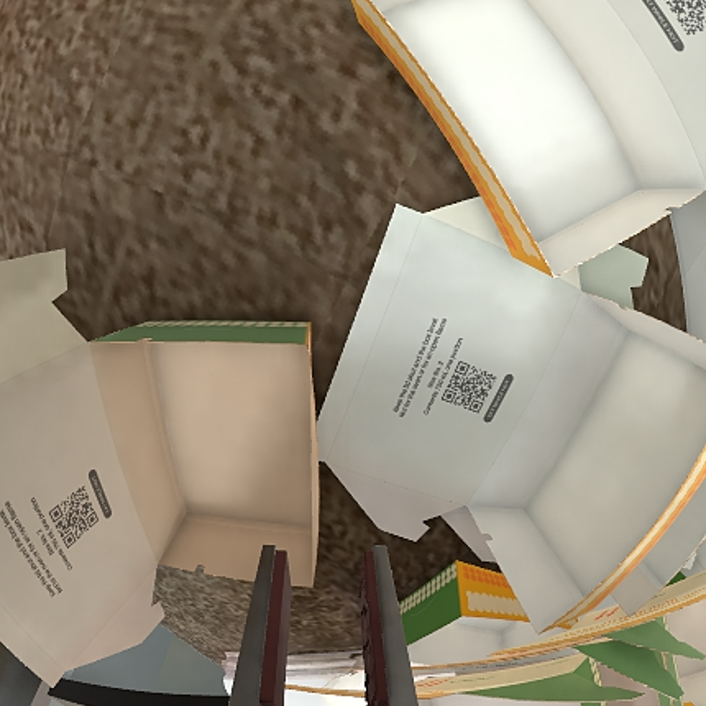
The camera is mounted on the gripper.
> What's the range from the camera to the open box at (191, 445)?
24.3 centimetres.
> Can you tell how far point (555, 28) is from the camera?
14.4 centimetres.
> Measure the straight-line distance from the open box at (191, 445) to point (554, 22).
36.0 centimetres.
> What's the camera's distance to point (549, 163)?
17.3 centimetres.
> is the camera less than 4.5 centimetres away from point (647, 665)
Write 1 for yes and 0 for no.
0
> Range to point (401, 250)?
20.3 centimetres.
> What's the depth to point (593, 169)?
17.2 centimetres.
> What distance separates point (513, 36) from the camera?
15.4 centimetres.
